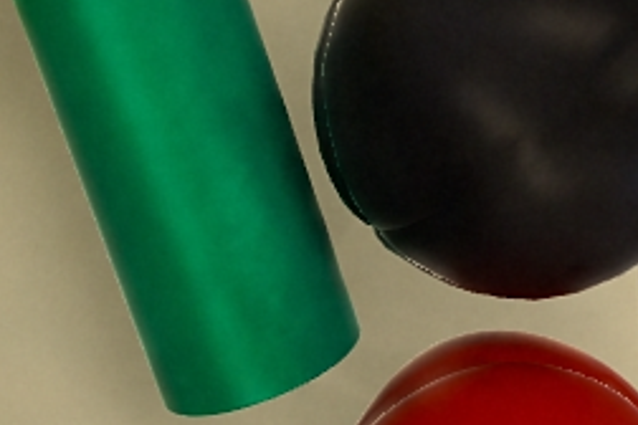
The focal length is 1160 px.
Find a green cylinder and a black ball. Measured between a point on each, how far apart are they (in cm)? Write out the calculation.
Green cylinder: pixel (249, 254), depth ≈ 14.9 cm
Black ball: pixel (489, 34), depth ≈ 13.3 cm
Offset across the image ≈ 4.1 cm
Depth offset = 14.9 − 13.3 = 1.6 cm
Distance = √(offset across the image² + depth offset²) = √(4.1² + 1.6²) = 4.4 cm
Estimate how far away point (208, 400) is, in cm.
15.1
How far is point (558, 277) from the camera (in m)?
0.146
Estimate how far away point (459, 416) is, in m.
0.148
